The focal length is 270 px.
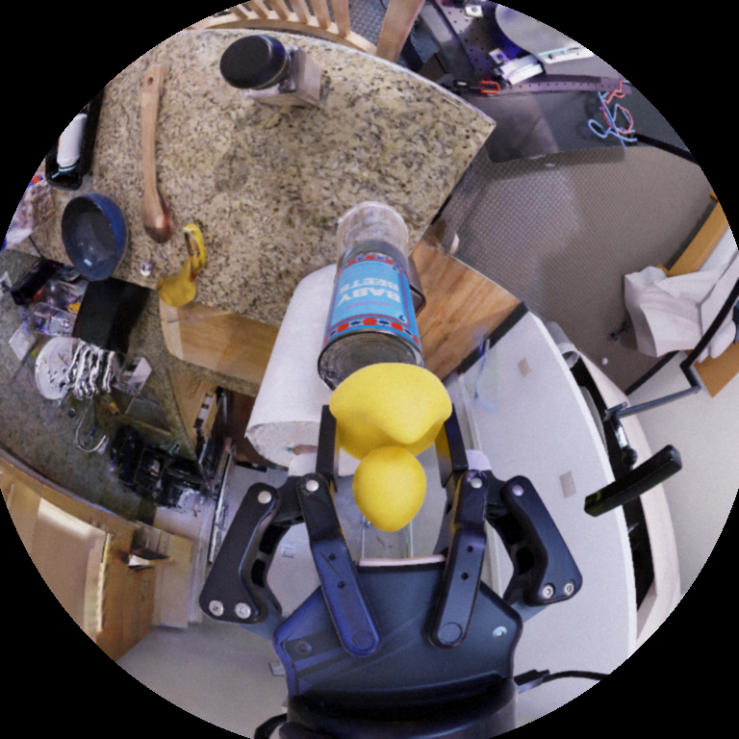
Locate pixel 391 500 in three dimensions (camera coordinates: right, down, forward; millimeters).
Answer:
(9, 52, 97)

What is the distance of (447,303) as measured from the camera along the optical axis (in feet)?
5.206

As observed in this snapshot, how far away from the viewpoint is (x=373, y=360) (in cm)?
18.0

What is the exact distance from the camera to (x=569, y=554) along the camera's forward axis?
0.063 m

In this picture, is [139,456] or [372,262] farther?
[139,456]

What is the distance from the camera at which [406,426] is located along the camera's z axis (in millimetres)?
92

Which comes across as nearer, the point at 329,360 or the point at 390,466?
the point at 390,466

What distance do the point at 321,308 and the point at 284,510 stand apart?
27.1 centimetres

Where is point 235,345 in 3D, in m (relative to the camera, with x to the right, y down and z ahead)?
(-0.360, -0.063, 0.654)

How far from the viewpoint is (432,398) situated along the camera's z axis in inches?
3.97

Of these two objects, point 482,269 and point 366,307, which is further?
point 482,269

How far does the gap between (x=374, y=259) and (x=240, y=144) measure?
0.279 meters

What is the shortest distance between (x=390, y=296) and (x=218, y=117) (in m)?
0.363

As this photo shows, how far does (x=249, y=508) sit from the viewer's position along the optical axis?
0.082 metres

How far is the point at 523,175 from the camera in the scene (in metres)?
0.925

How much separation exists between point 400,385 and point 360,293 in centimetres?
10.6

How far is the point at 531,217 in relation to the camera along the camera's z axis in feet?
3.593
